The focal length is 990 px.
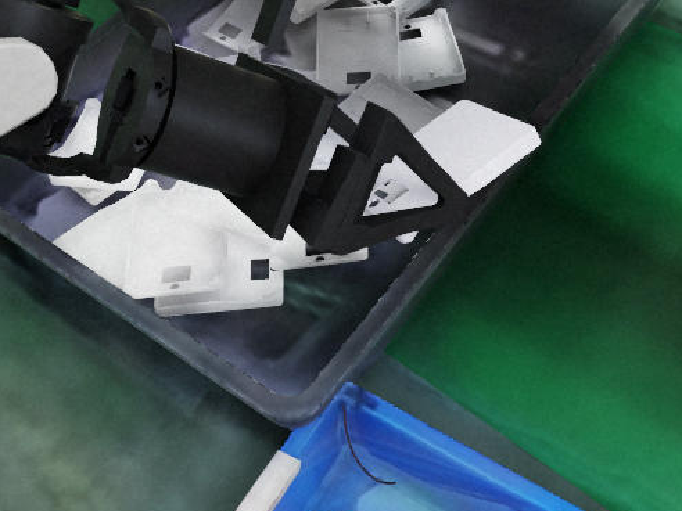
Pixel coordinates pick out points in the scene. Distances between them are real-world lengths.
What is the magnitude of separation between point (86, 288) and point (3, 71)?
28.4cm

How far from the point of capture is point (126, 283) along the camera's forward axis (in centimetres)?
65.7

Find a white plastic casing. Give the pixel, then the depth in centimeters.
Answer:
(466, 157), 49.5 centimeters

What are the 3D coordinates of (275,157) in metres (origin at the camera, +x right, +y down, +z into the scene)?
(-0.029, -0.044, 0.436)

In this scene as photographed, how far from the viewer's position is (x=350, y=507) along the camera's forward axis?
0.602m

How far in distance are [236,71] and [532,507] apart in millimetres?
281

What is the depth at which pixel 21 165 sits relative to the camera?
29.71 inches

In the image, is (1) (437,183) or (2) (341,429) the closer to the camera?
(1) (437,183)

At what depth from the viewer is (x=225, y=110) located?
0.420 metres

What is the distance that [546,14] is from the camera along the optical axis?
2.795 feet

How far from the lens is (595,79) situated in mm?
794

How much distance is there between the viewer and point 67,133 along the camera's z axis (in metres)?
0.781

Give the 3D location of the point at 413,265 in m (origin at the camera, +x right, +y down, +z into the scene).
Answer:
(0.045, 0.006, 0.611)

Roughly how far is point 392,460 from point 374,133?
24.2 centimetres

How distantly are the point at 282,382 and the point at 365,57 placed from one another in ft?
0.975

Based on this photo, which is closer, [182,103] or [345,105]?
[182,103]

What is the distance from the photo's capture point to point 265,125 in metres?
0.430

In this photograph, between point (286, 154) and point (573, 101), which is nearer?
point (286, 154)
